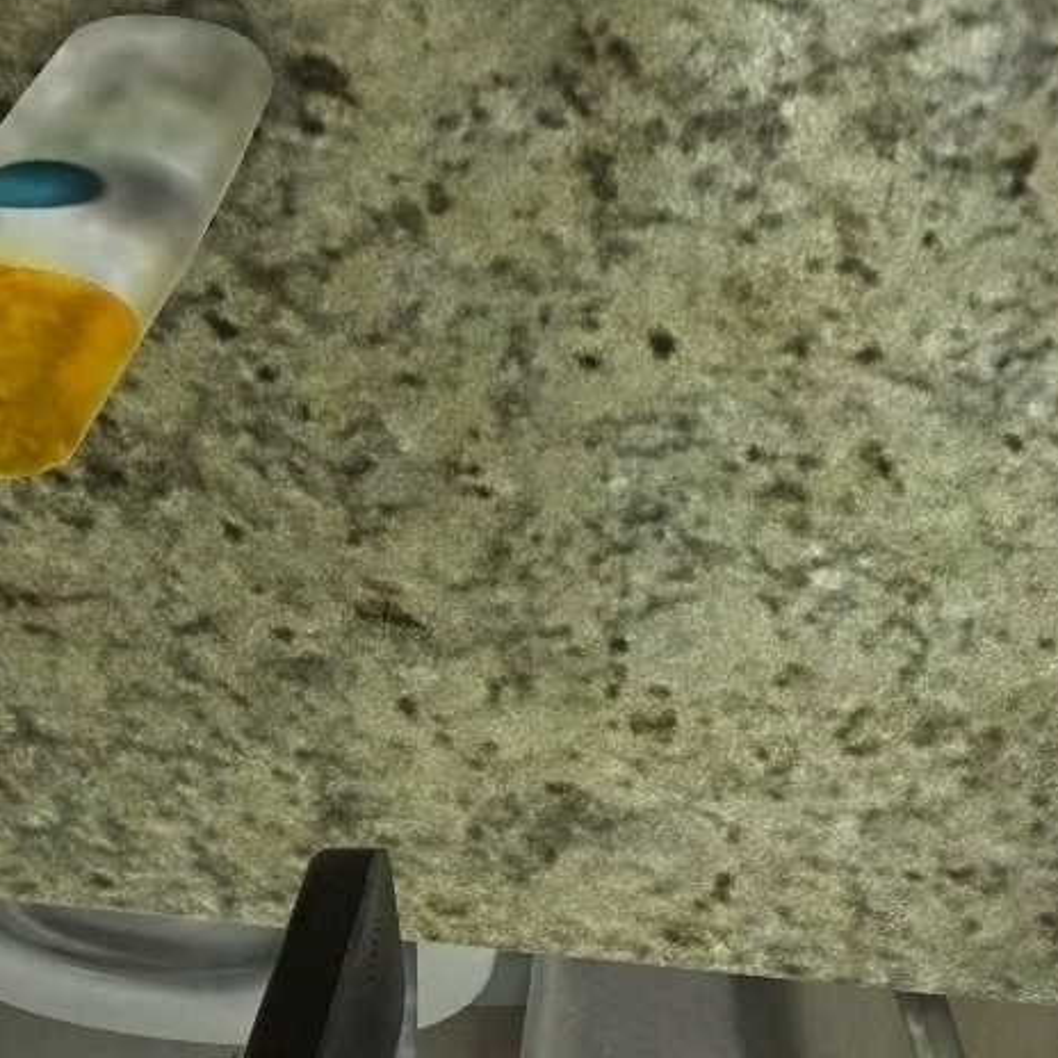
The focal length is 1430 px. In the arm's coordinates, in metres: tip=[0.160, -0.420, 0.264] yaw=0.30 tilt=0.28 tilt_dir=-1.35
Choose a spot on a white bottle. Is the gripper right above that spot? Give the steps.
White bottle: at (71, 147)
Spot straight below the gripper: (728, 131)
Error right in the image ≈ -0.111 m
Error up in the image ≈ 0.022 m
Image right, in the arm's axes = (cos(yaw), sin(yaw)) = (cos(0.30), sin(0.30)) = (0.955, 0.296)
Image up, in the arm's axes = (-sin(yaw), cos(yaw)) = (-0.296, 0.955)
Move = error right * image right + error up * image up = -0.111 * (0.955, 0.296) + 0.022 * (-0.296, 0.955) = (-0.113, -0.012) m
New position = tip + move = (0.160, -0.420) + (-0.113, -0.012) = (0.047, -0.432) m
Distance to move = sqrt((-0.113)^2 + (-0.012)^2) = 0.114 m
Lined up (within 0.02 m)? 0.114 >= 0.02, so no
